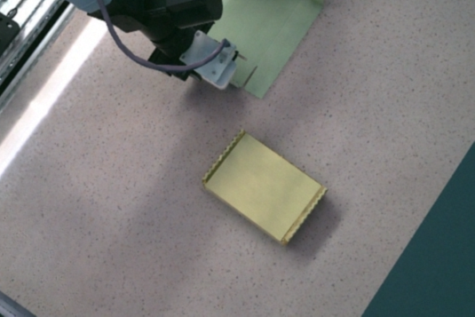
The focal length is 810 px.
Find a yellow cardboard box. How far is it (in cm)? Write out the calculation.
Pixel: (286, 192)
Endpoints: (220, 155), (306, 218)
Size in the image = √((306 − 220)² + (218 − 155)²) = 107 px
Physical size ≈ 15.7 cm
Depth = focal length × physical size / size in the image = 810 × 15.7 / 107 = 118.9 cm
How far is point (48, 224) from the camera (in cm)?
124.6
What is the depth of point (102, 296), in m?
1.207
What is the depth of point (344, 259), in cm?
119.3
